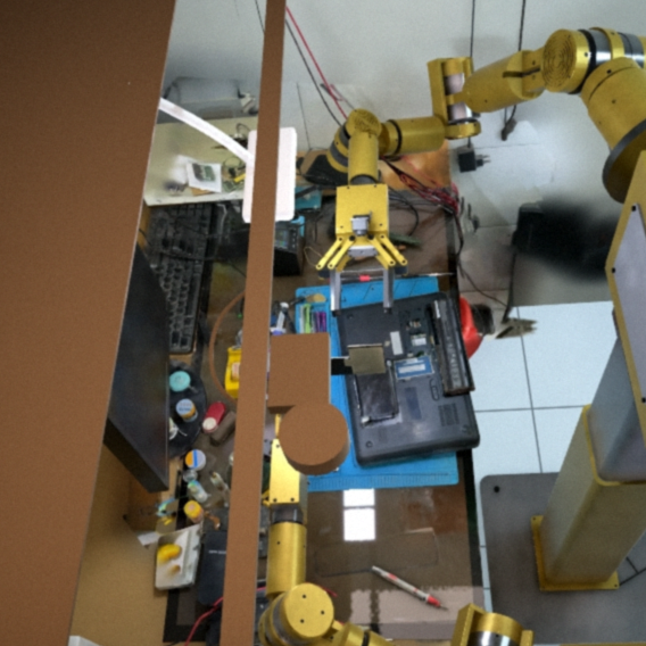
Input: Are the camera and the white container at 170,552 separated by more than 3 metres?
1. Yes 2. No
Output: 2
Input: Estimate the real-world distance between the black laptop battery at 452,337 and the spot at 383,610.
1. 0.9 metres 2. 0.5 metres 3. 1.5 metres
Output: 2
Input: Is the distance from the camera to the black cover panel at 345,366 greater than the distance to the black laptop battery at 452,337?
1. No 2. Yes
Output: 1
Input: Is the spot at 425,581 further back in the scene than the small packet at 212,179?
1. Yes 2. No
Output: 2
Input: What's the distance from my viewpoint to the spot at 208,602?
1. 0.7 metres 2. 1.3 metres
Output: 2
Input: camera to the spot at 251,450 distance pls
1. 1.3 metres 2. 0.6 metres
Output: 2
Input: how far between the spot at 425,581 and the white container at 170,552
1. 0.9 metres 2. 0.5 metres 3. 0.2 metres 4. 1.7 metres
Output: 2
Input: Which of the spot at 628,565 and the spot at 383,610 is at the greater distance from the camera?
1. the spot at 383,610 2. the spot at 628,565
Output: 2
